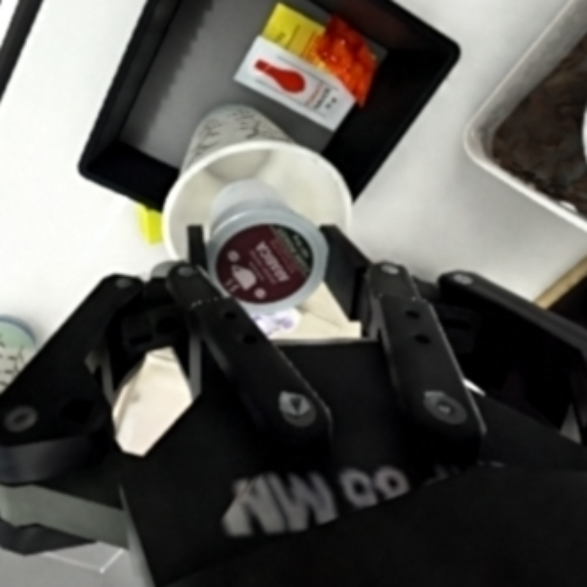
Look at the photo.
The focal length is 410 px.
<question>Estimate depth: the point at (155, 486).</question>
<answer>Its depth is about 72 millimeters.</answer>
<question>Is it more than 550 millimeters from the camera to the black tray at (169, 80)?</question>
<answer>no</answer>
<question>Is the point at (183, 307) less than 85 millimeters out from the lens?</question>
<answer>no</answer>
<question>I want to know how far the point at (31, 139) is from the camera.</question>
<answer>Depth: 236 millimeters.</answer>
